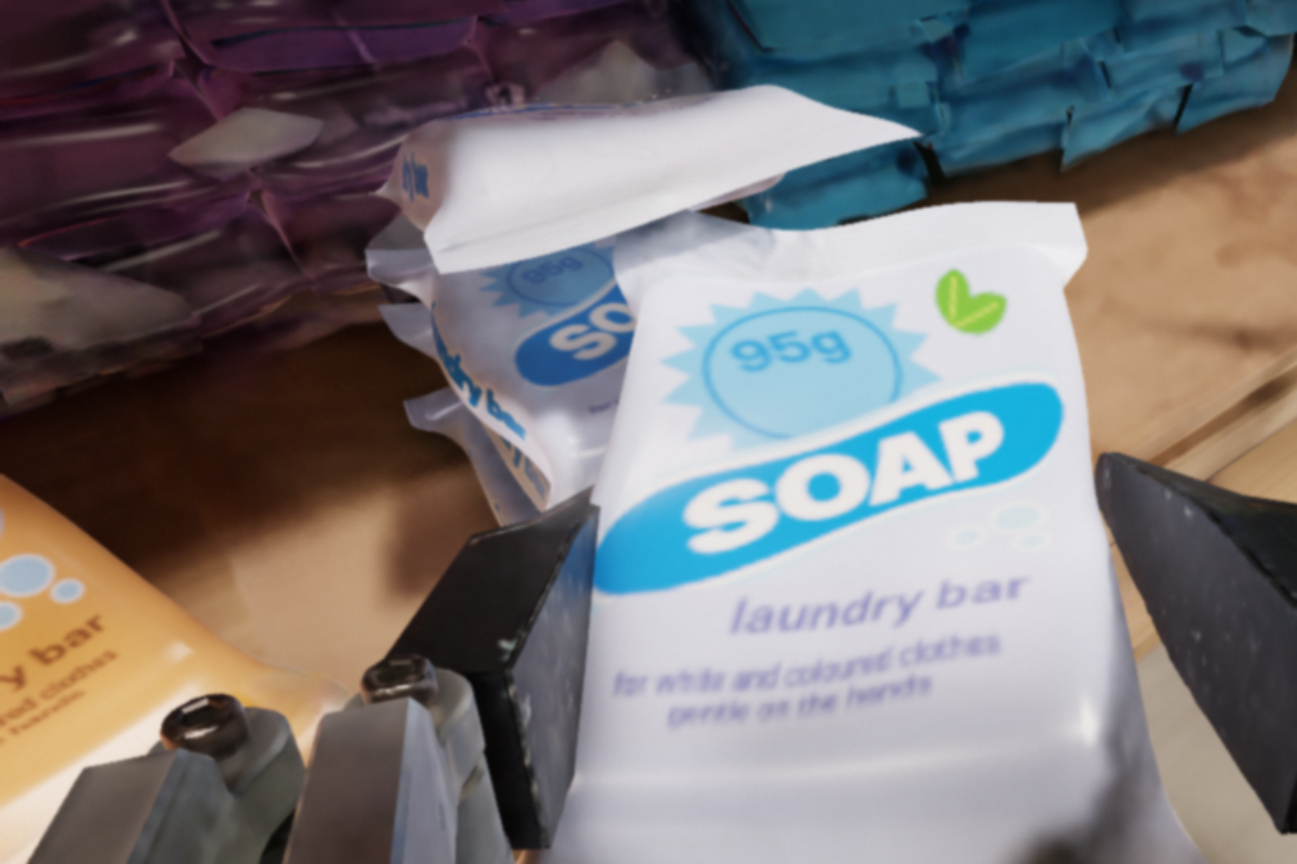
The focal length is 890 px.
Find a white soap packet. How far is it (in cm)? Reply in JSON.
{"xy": [517, 188], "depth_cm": 15.0}
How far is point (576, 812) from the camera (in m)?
0.092
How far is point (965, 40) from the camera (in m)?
0.339
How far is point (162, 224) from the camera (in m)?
0.246
